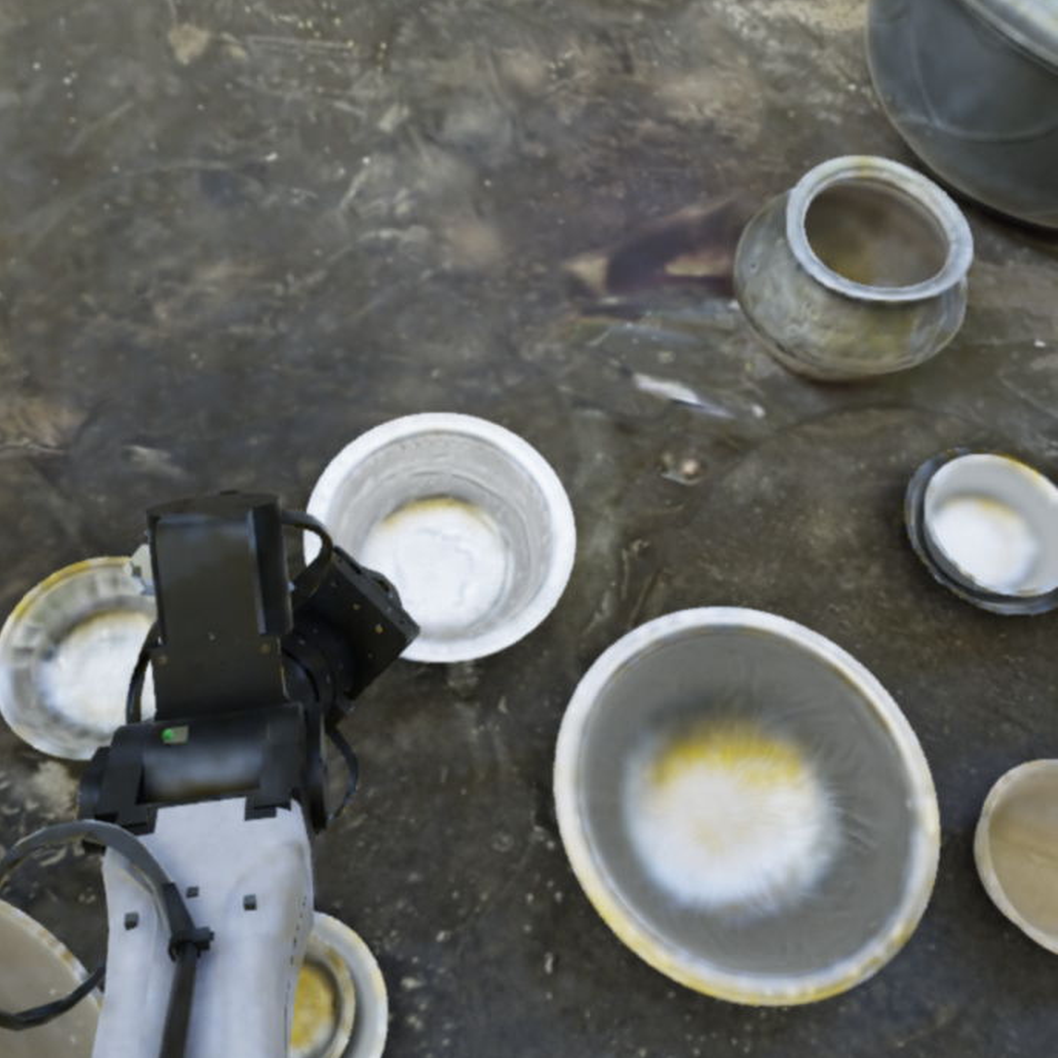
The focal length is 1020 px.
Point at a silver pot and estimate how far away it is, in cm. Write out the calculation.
Location: (838, 277)
Endpoints: (736, 248), (966, 279)
Size in pixels = sqrt((966 - 736)^2 + (279 - 248)^2) = 232 px
Actual size: about 16.3 cm
Depth = focal length * actual size / size in pixels = 1020 * 16.3 / 232 = 71.7 cm
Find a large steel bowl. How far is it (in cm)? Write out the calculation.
Location: (693, 767)
Endpoints: (617, 936), (874, 679)
Size in pixels = sqrt((874 - 617)^2 + (936 - 679)^2) = 363 px
Actual size: about 22.0 cm
Depth = focal length * actual size / size in pixels = 1020 * 22.0 / 363 = 61.8 cm
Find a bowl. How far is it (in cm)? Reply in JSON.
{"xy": [981, 507], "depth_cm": 75.8}
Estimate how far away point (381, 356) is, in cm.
78.9
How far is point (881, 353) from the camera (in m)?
0.73
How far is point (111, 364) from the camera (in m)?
0.77
